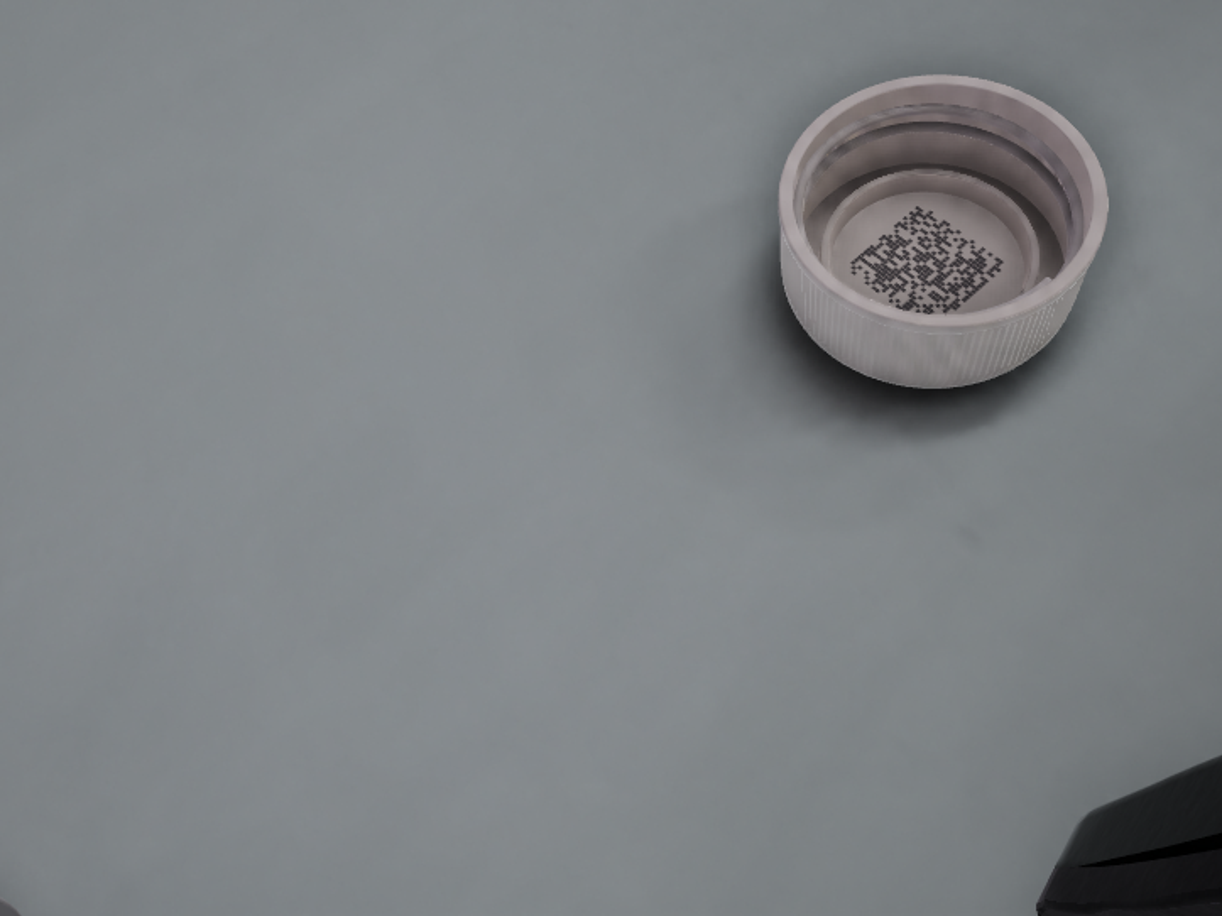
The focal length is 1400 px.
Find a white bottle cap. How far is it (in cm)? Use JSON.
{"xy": [898, 271], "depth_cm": 14.8}
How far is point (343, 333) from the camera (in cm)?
16.0
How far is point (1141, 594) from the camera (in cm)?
12.8
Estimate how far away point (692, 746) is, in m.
0.130
